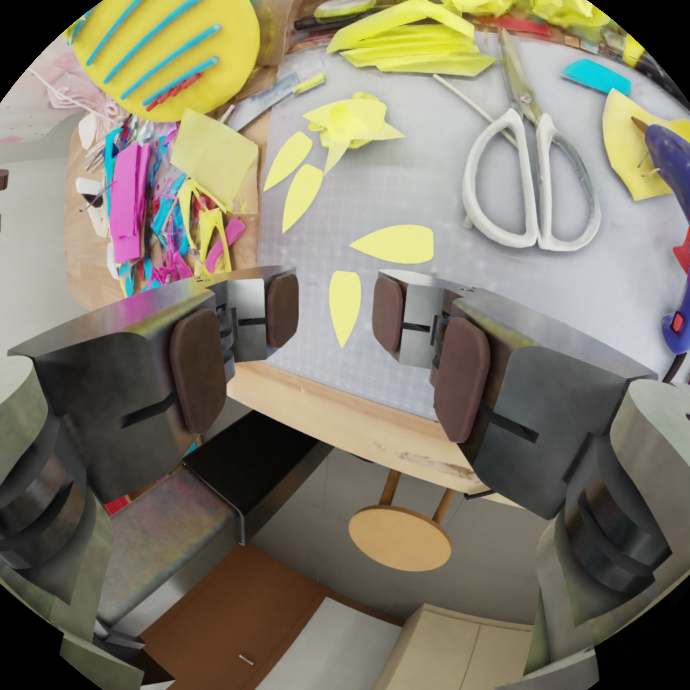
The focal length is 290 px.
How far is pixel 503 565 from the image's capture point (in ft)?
3.51

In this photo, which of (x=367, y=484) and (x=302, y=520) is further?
(x=302, y=520)

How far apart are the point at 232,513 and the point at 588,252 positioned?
473mm

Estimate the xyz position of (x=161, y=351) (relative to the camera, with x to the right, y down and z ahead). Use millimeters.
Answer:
(-37, 1, 51)

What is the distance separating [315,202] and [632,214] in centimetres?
22.4

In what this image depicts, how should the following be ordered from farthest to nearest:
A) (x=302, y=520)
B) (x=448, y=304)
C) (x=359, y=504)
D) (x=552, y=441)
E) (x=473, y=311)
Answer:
(x=302, y=520) → (x=359, y=504) → (x=448, y=304) → (x=473, y=311) → (x=552, y=441)

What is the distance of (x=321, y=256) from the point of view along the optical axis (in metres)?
0.21

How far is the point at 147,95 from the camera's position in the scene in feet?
0.57

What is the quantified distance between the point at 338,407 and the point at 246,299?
166mm

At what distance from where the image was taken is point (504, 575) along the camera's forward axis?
108.4 centimetres

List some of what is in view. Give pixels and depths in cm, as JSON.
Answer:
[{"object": "white scissors", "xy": [525, 101], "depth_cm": 10.5}, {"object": "light yellow foam sheet", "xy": [224, 172], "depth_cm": 21.9}, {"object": "yellow foam petal", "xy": [346, 288], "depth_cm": 20.8}, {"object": "small yellow foam flower", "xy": [336, 146], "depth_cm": 15.3}]

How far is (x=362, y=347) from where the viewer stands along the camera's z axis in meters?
0.22

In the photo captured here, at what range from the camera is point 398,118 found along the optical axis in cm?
15.3

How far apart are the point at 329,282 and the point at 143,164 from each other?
0.966 ft

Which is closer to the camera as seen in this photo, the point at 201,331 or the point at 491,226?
the point at 201,331

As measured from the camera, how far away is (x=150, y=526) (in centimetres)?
26.9

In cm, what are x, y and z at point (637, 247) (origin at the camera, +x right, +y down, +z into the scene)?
(18.2, -6.1, 10.7)

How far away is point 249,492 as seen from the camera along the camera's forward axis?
0.37 meters
